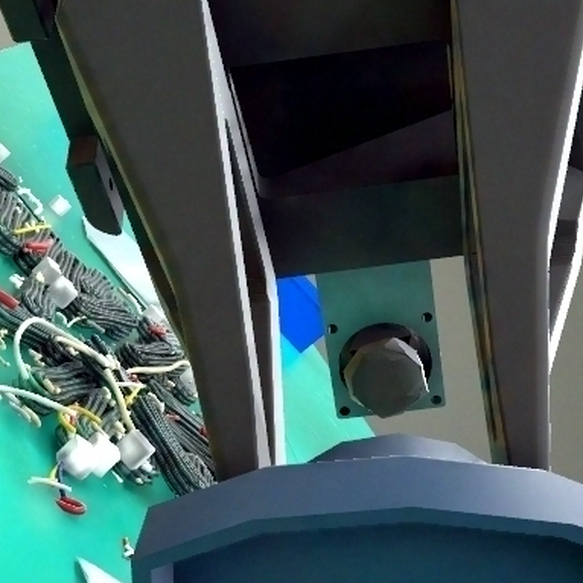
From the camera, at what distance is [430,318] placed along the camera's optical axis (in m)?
0.240

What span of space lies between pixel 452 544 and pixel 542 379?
0.023 meters

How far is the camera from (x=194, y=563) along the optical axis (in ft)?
0.352

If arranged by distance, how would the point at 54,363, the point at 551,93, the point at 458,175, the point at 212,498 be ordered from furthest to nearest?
the point at 54,363, the point at 458,175, the point at 551,93, the point at 212,498

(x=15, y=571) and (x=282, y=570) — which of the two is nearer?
(x=282, y=570)

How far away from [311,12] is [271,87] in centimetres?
3.8

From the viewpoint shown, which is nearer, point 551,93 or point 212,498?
point 212,498

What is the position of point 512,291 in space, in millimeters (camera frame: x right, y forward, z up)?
(25, 122, 0)

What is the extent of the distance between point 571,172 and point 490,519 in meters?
0.088

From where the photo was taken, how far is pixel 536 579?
106 mm

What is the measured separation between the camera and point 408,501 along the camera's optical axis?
0.098 meters

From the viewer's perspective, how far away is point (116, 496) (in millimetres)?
699

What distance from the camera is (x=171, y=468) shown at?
2.425 ft

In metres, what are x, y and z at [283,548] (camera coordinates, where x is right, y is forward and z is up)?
(-0.001, 0.106, -0.025)

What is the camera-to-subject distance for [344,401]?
0.248 meters

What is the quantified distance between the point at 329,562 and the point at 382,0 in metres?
0.082

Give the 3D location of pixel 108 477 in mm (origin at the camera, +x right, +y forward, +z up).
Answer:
(-118, 717, -120)

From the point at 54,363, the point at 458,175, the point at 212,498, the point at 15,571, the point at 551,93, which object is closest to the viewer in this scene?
the point at 212,498

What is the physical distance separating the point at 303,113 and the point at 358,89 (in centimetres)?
1.1

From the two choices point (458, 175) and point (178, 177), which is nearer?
point (178, 177)

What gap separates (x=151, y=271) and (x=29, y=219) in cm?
89.9

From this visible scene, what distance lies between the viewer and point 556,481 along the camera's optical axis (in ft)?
0.344

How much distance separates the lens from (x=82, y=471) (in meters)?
0.652
